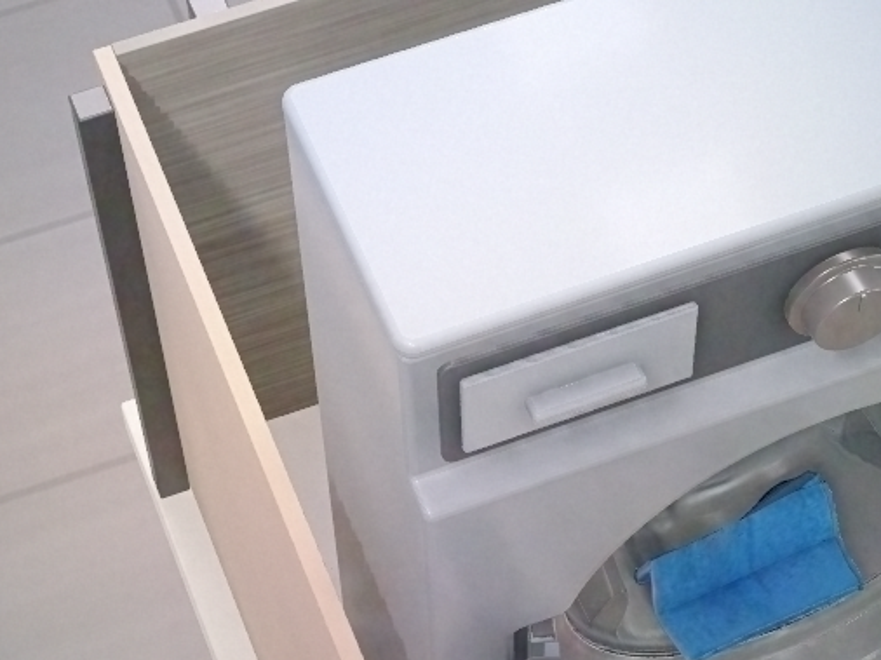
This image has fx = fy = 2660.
Operator: real length of the blue cloth seen at (688,582)? No need to be exact. Answer in a sentence.
Robot: Physically, the blue cloth seen at (688,582) is about 11 centimeters in length.
Operator: What's the blue cloth seen at (688,582)'s width? No need to be exact. Answer in a sentence.
Robot: A grasp on the blue cloth seen at (688,582) requires a jaw opening of about 6 centimeters.
Operator: Checking: how far is the blue cloth seen at (688,582) from my camera right now? No need to be exact. Answer in a sentence.
Robot: From the lens, the blue cloth seen at (688,582) is about 134 centimeters away.
Operator: From the camera, how far is the washing machine soap drawer? No need to be exact. Answer in a sentence.
Robot: The camera is separated from the washing machine soap drawer by 106 centimeters.
